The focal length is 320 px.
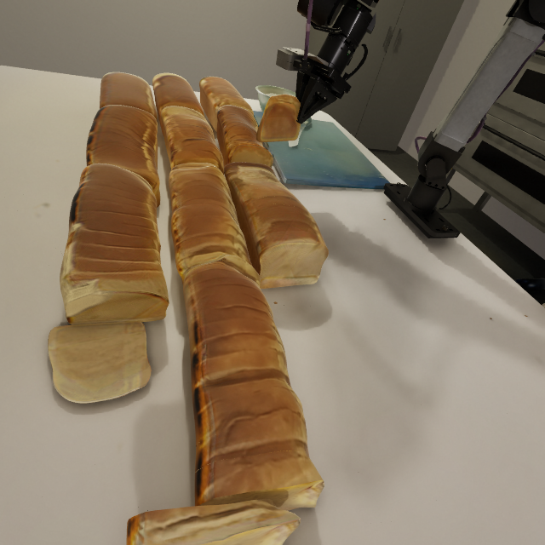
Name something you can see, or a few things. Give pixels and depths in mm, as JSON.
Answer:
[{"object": "blue cutting board", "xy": [298, 165], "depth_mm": 802}]

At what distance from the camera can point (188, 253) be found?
405 millimetres

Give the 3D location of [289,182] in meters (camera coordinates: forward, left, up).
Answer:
(0.739, -0.038, 0.206)

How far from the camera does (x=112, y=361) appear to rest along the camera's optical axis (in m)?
0.34

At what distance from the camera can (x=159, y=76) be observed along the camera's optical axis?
0.90 meters

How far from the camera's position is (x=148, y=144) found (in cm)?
64.2

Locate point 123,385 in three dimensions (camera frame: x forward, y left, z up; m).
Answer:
(0.329, 0.152, -0.115)

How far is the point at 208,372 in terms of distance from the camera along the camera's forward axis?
10.69 inches

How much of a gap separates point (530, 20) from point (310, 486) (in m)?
0.68

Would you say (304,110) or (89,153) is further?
(304,110)

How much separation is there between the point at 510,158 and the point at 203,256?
2271 millimetres

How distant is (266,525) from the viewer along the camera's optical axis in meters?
0.20

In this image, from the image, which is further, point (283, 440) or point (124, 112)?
point (124, 112)

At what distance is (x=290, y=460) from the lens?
24.0cm

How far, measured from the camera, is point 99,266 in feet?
1.14

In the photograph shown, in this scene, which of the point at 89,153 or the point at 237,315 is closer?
the point at 237,315

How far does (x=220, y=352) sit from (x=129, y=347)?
0.456 feet

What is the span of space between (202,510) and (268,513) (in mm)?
43
